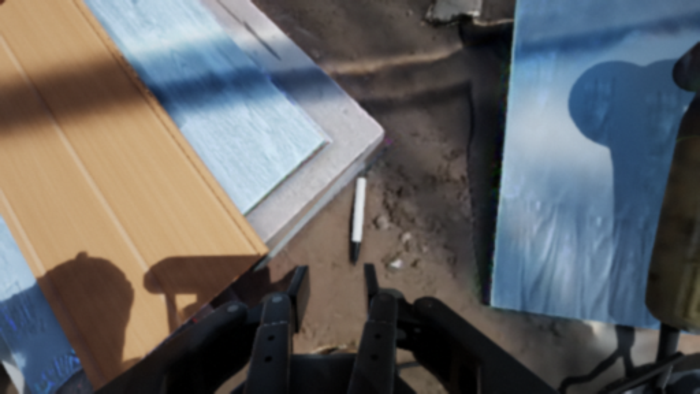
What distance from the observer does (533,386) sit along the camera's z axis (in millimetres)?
67

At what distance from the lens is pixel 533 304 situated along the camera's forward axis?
253 mm

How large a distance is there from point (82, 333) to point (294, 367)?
0.303 m

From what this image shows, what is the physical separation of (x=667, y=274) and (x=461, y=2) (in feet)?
1.281

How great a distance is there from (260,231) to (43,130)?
0.913ft

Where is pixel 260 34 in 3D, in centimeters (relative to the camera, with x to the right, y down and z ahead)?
(-10.4, -18.8, 27.3)

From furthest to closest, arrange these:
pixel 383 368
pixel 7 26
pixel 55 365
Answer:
pixel 7 26 → pixel 55 365 → pixel 383 368

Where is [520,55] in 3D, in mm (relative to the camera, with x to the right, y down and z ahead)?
(186, -155, 258)

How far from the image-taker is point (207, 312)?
0.818 ft

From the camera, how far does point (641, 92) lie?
0.804ft

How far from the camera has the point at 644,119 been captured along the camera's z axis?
243 millimetres

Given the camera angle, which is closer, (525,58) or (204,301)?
(204,301)

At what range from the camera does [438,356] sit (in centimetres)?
10.5

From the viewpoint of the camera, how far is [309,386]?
72 mm

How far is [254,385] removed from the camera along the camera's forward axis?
2.58 inches

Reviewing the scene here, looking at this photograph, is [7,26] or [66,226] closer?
[66,226]

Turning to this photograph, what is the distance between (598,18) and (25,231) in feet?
2.160

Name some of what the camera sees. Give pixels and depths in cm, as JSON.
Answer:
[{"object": "light blue board", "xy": [226, 125], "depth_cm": 24.6}, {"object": "white marker pen", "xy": [357, 241], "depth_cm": 29.0}, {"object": "pale rectangular slab", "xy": [6, 356], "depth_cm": 25.7}]
